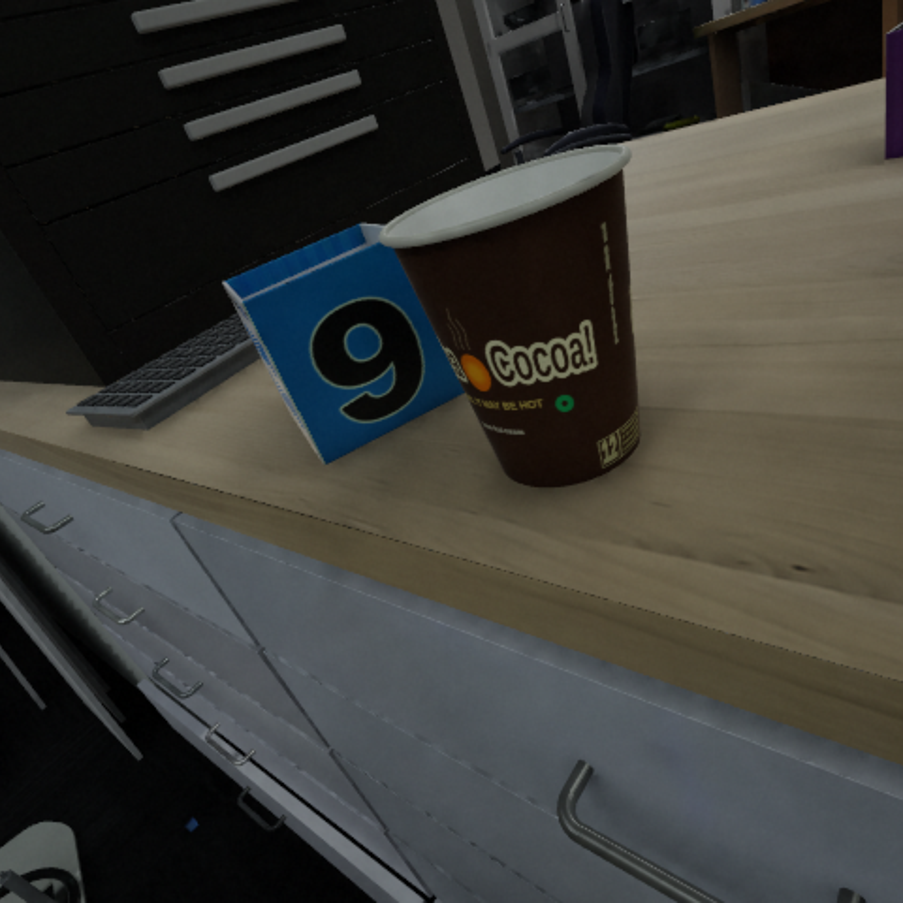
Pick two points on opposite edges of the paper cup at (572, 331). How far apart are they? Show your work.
Physical size ≈ 12.6 cm
Edges: (494, 173), (633, 452)
Apparent size = √((633 - 494)² + (452 - 173)²) = 312 px
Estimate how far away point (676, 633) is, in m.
0.18
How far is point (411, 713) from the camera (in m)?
0.39
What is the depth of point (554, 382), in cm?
21.8
